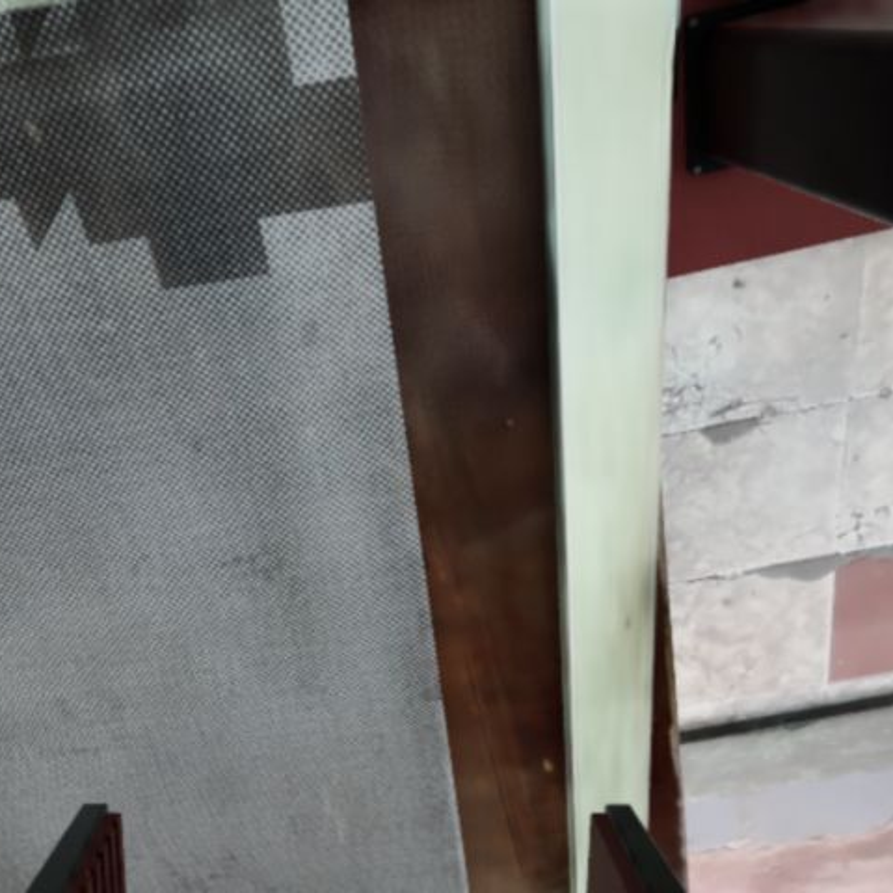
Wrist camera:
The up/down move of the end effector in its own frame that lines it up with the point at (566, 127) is 0.16 m up.
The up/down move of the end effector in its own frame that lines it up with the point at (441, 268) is 0.12 m up.
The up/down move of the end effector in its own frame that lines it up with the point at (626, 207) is 0.14 m up.
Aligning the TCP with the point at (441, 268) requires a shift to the right.
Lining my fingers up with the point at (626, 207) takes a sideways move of 0.10 m to the right.
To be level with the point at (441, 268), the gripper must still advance 0.18 m.
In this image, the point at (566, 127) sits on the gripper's right.
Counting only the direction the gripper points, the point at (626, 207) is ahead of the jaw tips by 0.15 m.
